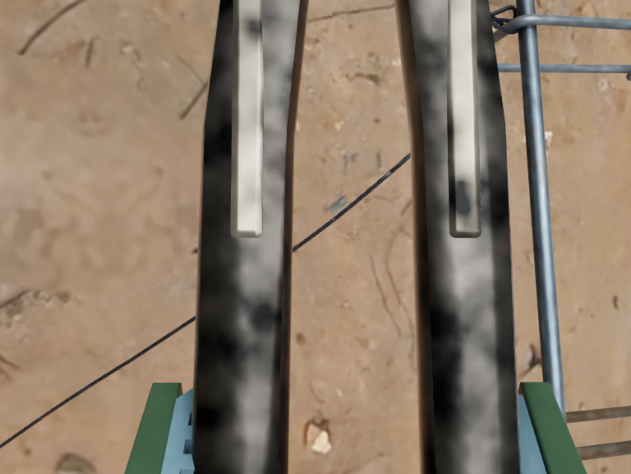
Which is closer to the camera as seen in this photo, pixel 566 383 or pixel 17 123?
pixel 17 123

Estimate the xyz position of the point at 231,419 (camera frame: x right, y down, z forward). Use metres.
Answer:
(-0.009, 0.020, 0.079)

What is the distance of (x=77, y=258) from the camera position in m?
0.522

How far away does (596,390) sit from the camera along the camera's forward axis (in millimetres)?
611

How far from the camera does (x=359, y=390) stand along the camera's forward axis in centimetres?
56.0

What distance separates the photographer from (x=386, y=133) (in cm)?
59.9

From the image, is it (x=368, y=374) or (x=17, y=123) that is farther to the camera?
(x=368, y=374)

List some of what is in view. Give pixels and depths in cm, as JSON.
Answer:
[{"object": "grey rebar cage", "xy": [528, 62], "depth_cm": 33.6}]

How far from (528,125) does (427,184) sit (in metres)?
0.268

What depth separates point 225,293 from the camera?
8.1cm

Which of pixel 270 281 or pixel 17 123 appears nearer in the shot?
pixel 270 281

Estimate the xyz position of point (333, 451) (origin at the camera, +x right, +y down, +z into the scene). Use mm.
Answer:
(13, 161, 549)

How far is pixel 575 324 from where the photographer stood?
2.018ft

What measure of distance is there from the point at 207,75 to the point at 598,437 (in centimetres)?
43.4

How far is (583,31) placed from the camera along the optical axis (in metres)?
0.659

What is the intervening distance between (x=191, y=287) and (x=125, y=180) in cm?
9.3

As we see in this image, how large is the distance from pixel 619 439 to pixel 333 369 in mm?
254

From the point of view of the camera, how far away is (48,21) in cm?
53.8
